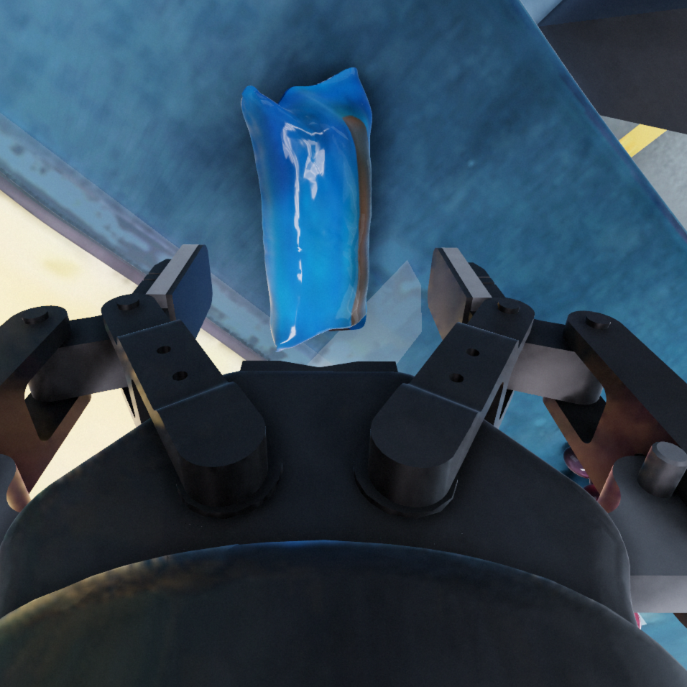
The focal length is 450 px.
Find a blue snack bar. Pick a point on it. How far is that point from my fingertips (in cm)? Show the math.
Where the fingertips would meet: at (320, 269), depth ~ 15.4 cm
Blue snack bar: at (333, 228), depth ~ 17.6 cm
Forward = object depth - fingertip depth = 17.6 - 15.4 = 2.2 cm
Right of the fingertips ~ 0.4 cm
Down from the fingertips ~ -1.8 cm
Total distance = sqrt(forward**2 + right**2 + down**2) = sqrt(2.2**2 + 0.4**2 + (-1.8)**2) = 2.9 cm
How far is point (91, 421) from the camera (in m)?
0.266
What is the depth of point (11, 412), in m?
0.083
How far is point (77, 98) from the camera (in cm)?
18.8
